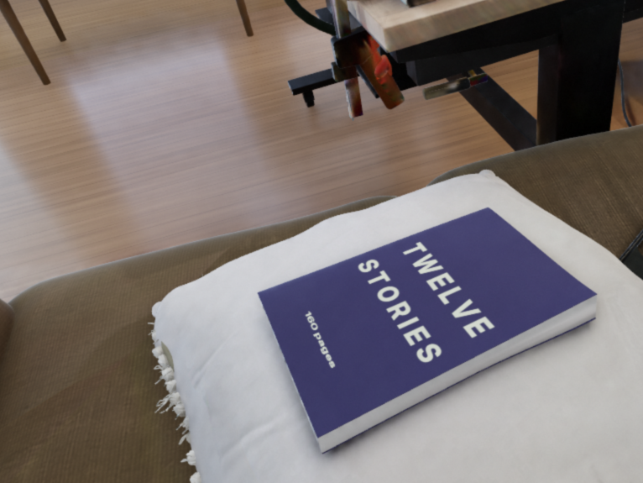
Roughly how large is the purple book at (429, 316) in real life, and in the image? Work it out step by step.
Real size ≈ 22.7 cm
Edge pixels: (289, 373), (558, 264)
Size in the image = √((558 - 289)² + (373 - 264)²) = 290 px
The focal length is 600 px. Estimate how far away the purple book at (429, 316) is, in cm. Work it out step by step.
Depth = focal length × real size / size in the image = 600 × 22.7 / 290 = 47.0 cm
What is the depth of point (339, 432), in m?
0.392
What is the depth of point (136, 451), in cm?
55.4
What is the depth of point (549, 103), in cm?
90.7
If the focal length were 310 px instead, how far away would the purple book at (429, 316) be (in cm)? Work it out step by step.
Depth = focal length × real size / size in the image = 310 × 22.7 / 290 = 24.3 cm
